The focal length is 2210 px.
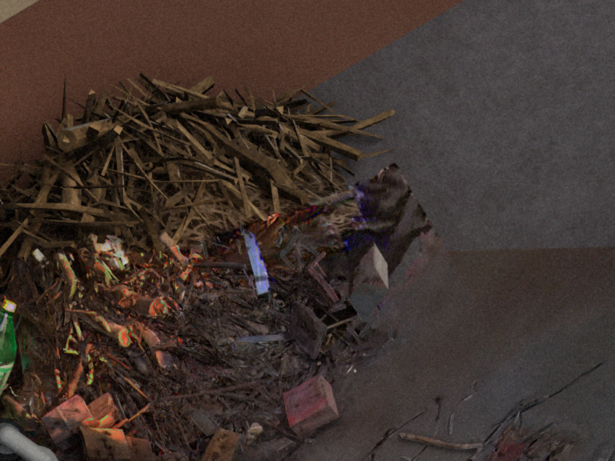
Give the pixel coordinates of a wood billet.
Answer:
(65,423)

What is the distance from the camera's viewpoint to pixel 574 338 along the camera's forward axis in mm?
4144

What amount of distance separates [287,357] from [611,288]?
68.4cm

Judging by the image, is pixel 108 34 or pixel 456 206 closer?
pixel 456 206

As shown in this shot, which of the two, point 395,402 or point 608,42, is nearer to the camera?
point 395,402

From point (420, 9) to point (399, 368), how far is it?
3.918ft

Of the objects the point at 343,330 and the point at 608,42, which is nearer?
the point at 343,330

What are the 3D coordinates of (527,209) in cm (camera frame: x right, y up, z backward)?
(44.9, 4.3, -450.5)

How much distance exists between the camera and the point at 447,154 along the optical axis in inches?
188.05

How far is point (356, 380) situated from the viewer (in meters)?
4.336

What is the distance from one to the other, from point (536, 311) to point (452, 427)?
1.007 ft

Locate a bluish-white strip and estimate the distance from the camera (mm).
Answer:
(254, 249), 4391 mm

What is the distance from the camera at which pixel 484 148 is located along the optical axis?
4.729 m

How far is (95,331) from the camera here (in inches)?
176.95

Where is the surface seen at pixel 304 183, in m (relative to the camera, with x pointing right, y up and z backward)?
(-0.006, 0.101, -4.766)

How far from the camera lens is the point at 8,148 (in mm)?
5116

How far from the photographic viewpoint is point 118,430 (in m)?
4.287

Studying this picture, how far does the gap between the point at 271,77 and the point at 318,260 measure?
3.127 feet

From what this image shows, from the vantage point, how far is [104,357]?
179.02 inches
